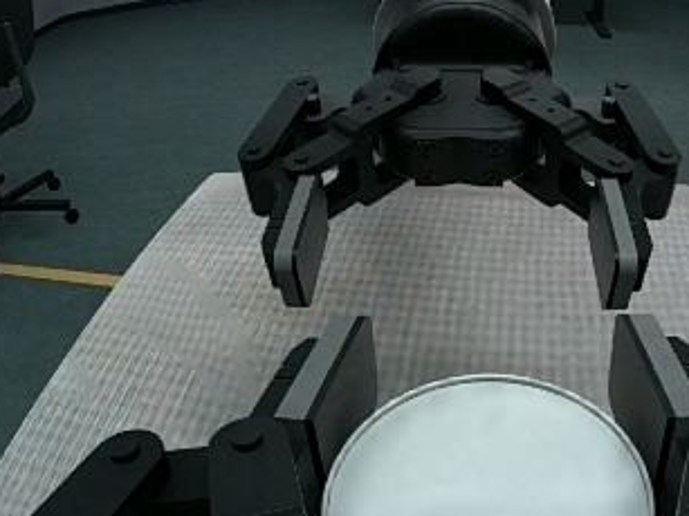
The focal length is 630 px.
the camera and the surface at x=501, y=259 less than 100 centimetres apart? Yes or no?

yes

the camera and the surface at x=173, y=467 less than 20 centimetres apart? Yes or no?

yes

the camera and the surface at x=283, y=330 less than 65 centimetres apart? Yes or no?

yes

